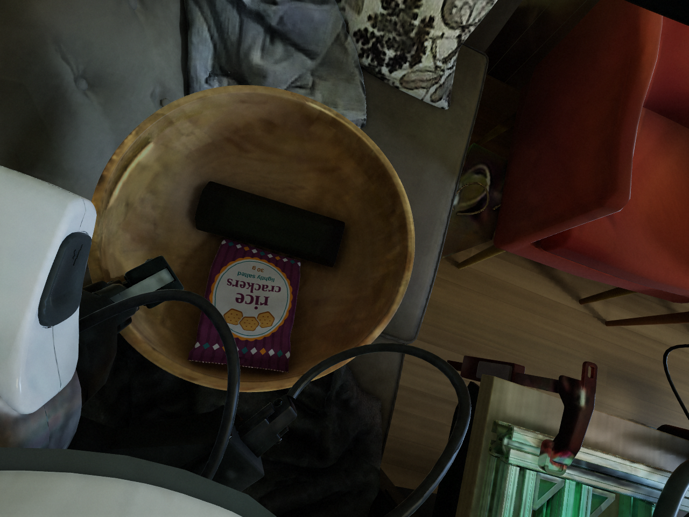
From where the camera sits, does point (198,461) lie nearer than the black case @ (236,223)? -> Yes.
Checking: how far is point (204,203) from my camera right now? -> 357 mm.
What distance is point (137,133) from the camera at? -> 282 mm.
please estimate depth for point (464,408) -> 142 mm.
